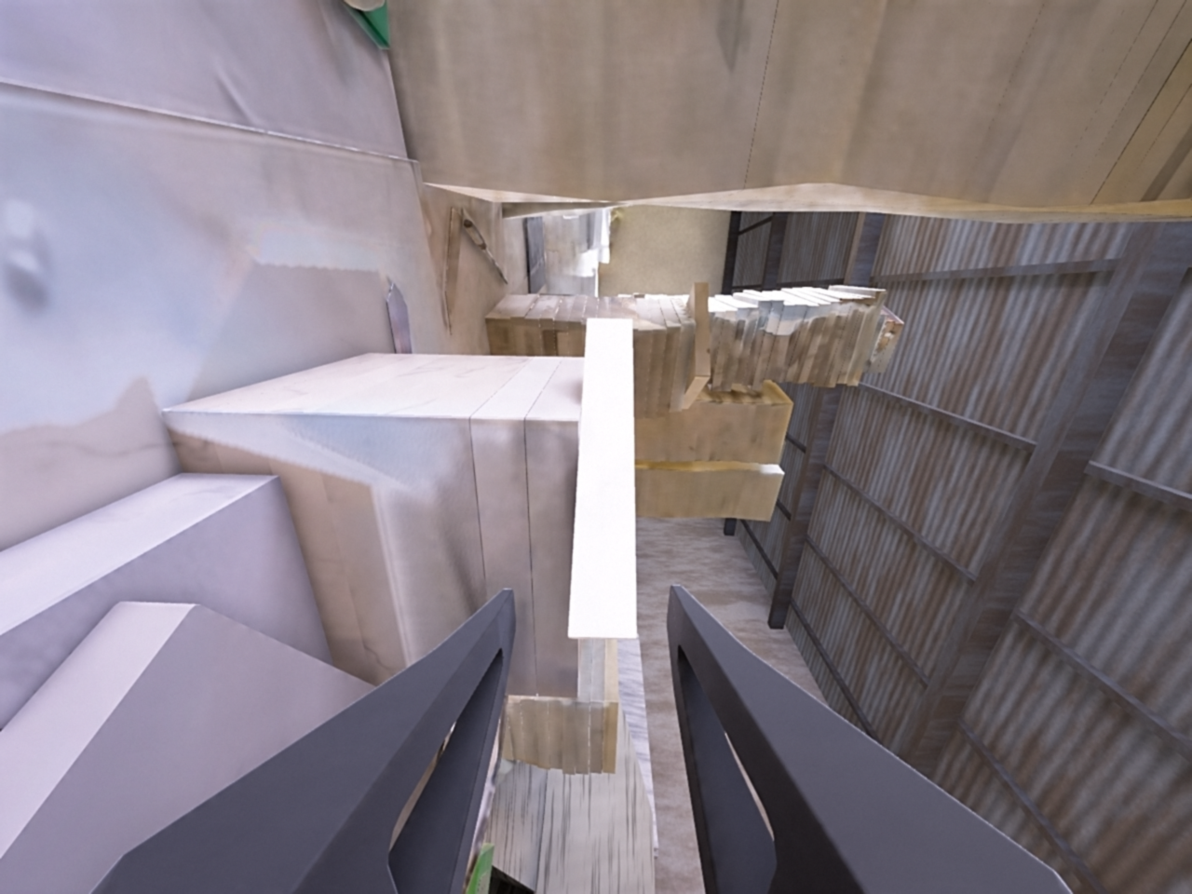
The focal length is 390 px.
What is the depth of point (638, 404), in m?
0.434
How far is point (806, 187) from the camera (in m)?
0.270
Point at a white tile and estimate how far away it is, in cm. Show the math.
Pixel: (606, 550)
Edge pixels: (577, 479), (634, 479)
Apparent span = 634 − 577 = 57 px
Actual span ≈ 1.5 cm
Distance = focal length × actual span / apparent span = 390 × 1.5 / 57 = 10.3 cm
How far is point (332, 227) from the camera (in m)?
0.170
